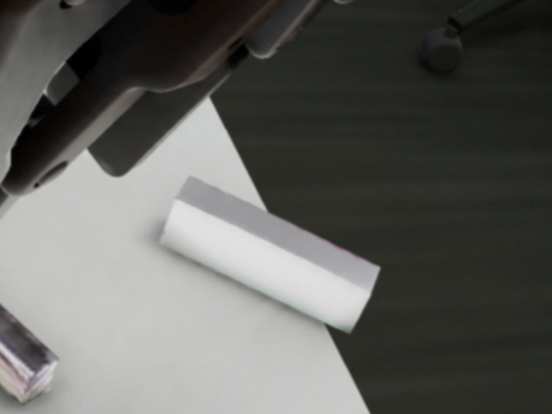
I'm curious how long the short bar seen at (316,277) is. 5.8 cm.
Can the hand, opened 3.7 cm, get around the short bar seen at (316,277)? Yep.
